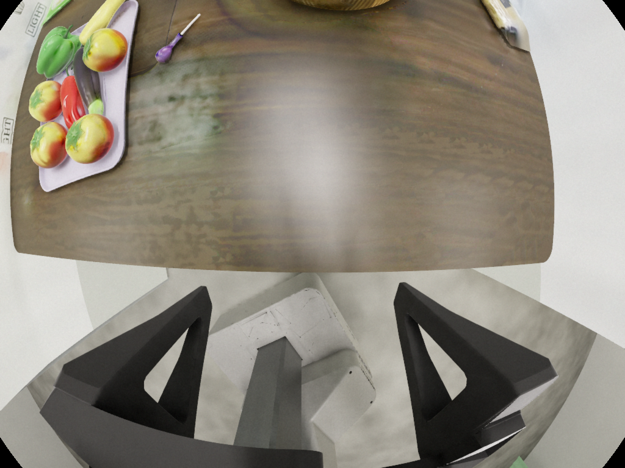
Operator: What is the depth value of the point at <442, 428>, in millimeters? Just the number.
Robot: 62
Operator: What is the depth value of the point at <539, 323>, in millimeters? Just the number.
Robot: 1186
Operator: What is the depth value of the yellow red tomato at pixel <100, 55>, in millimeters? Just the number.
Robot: 195
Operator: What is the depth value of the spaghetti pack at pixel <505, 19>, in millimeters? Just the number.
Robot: 228
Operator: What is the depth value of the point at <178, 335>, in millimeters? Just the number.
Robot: 80
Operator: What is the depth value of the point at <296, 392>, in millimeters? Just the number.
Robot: 648
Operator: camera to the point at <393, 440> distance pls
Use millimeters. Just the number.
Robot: 1272
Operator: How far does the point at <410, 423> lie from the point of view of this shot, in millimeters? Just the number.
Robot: 1248
